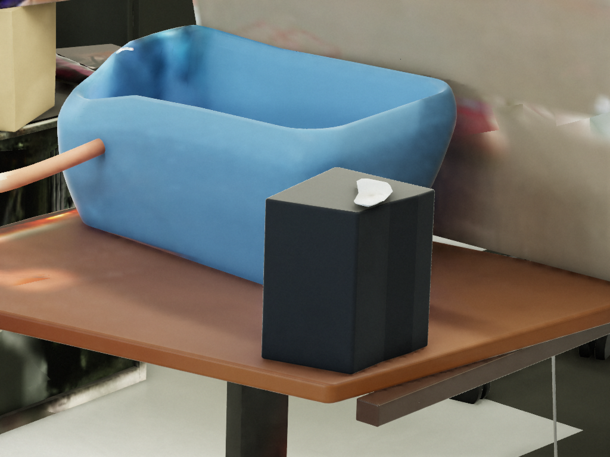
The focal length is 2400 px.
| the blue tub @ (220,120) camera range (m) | 2.17 |
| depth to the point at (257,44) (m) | 2.44 |
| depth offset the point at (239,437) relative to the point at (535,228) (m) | 0.35 |
